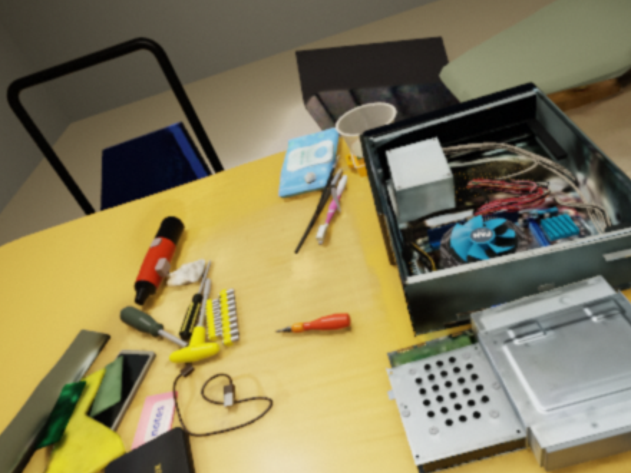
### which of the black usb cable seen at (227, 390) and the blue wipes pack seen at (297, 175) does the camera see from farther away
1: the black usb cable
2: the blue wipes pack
2: the blue wipes pack

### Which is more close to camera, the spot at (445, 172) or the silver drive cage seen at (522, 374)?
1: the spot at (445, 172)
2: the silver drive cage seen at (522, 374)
2: the silver drive cage seen at (522, 374)

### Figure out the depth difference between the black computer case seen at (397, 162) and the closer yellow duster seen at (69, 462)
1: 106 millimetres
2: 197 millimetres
2: 197 millimetres

